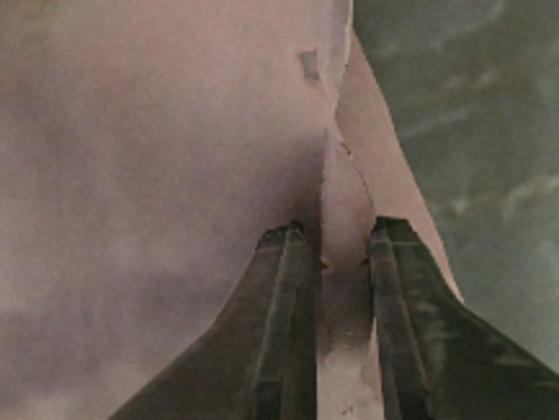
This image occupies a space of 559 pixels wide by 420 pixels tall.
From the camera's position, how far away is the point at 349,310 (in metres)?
0.140

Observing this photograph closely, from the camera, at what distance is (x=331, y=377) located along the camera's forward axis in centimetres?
16.0

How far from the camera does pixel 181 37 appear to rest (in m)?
0.139

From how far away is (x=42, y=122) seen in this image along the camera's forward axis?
140 millimetres

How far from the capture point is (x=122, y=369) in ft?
0.507

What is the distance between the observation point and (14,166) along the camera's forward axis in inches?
5.60

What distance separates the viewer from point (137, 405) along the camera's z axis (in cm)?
9.2

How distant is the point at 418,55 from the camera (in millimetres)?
164

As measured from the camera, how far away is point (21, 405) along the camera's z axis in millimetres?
154
